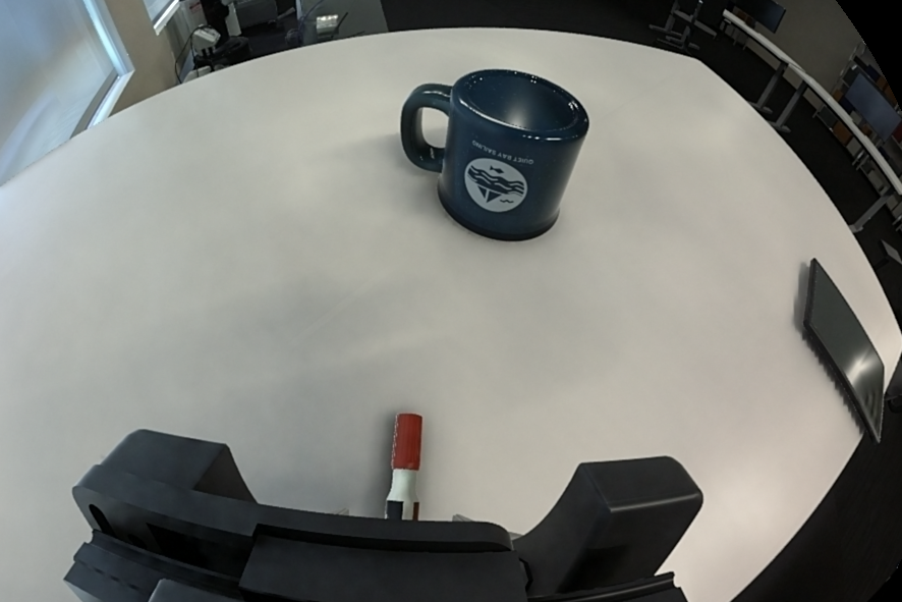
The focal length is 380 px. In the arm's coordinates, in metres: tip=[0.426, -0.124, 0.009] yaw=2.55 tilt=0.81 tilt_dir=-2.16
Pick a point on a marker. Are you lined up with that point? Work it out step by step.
Marker: at (401, 496)
Going straight down, the gripper lands at: (401, 515)
Offset right in the image ≈ 0.000 m
Offset up in the image ≈ 0.009 m
Image right, in the arm's axes = (cos(yaw), sin(yaw)) = (cos(2.55), sin(2.55)) = (-0.830, 0.558)
Image up, in the arm's axes = (-sin(yaw), cos(yaw)) = (-0.558, -0.830)
Move = offset right × image right + offset up × image up = 0.000 × (-0.830, 0.558) + 0.009 × (-0.558, -0.830) = (-0.005, -0.007) m
New position = tip + move = (0.426, -0.124) + (-0.005, -0.007) = (0.421, -0.131) m
Distance to move = √((-0.005)² + (-0.007)²) = 0.009 m
Lined up (within 0.02 m)? 0.009 < 0.02, so yes
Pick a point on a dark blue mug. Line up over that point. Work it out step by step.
Dark blue mug: at (504, 152)
Going straight down, the gripper lands at: (401, 515)
Offset right in the image ≈ 0.052 m
Offset up in the image ≈ 0.195 m
Image right, in the arm's axes = (cos(yaw), sin(yaw)) = (cos(2.55), sin(2.55)) = (-0.830, 0.558)
Image up, in the arm's axes = (-sin(yaw), cos(yaw)) = (-0.558, -0.830)
Move = offset right × image right + offset up × image up = 0.052 × (-0.830, 0.558) + 0.195 × (-0.558, -0.830) = (-0.152, -0.133) m
New position = tip + move = (0.426, -0.124) + (-0.152, -0.133) = (0.274, -0.257) m
Distance to move = √((-0.152)² + (-0.133)²) = 0.202 m
Lined up to begin with (within 0.02 m)? 0.202 ≥ 0.02, so no
